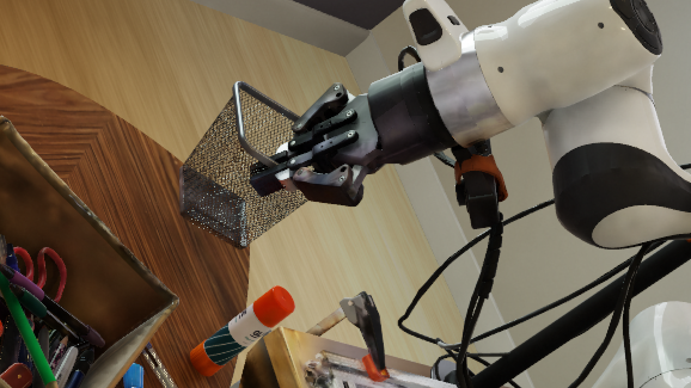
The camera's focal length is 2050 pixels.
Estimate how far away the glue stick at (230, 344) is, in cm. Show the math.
Actual size ~ 2.7 cm
Edge pixels: (219, 329), (238, 354)
Apparent size = sqrt((238 - 219)**2 + (354 - 329)**2) = 31 px
Distance = focal length * actual size / apparent size = 2050 * 2.7 / 31 = 178.5 cm
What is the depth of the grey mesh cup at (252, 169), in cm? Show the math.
Actual size ~ 13.1 cm
Edge pixels: (211, 233), (290, 111)
Apparent size = sqrt((290 - 211)**2 + (233 - 111)**2) = 145 px
Distance = focal length * actual size / apparent size = 2050 * 13.1 / 145 = 185.2 cm
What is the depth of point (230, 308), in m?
1.851
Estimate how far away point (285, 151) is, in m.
1.742
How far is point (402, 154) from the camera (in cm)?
168.3
